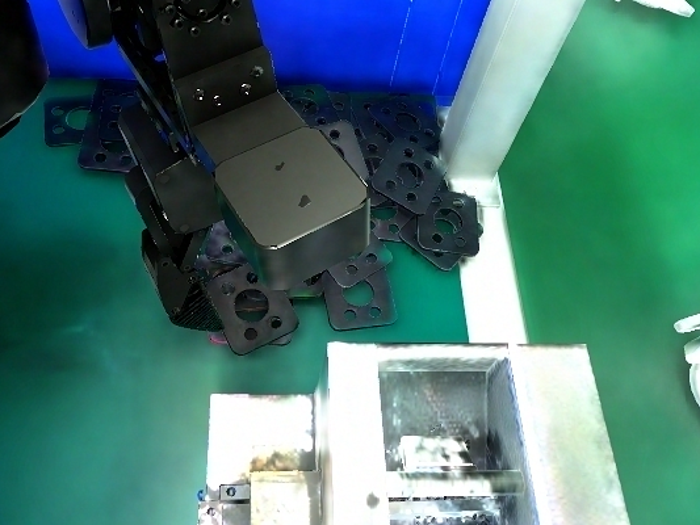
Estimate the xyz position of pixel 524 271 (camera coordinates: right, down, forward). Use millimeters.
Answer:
(141, 7, 556)

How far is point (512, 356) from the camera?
1.109 ft

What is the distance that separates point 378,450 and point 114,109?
39.5 centimetres

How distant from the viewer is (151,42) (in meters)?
0.252

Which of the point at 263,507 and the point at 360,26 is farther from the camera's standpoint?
the point at 360,26

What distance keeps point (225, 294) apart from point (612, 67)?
18.52 inches

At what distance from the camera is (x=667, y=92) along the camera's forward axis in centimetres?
69.3

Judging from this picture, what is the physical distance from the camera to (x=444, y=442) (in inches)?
13.32

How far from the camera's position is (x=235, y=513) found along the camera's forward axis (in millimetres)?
351

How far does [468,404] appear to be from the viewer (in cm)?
37.0

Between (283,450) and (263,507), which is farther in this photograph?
(283,450)

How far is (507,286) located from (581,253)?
79 mm

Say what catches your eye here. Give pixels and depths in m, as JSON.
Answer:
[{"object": "dark grey plate", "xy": [226, 302], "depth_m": 0.487}]

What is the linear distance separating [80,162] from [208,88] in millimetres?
315

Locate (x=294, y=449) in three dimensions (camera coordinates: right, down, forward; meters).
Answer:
(-0.030, 0.101, 0.372)

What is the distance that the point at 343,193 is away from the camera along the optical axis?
245mm

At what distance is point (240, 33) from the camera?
25.9cm

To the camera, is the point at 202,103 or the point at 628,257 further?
the point at 628,257
